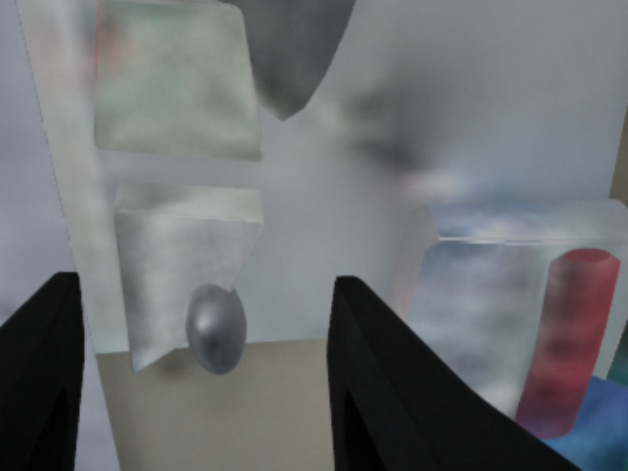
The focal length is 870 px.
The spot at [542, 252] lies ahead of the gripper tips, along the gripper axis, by three centimetres.
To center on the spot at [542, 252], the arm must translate right.
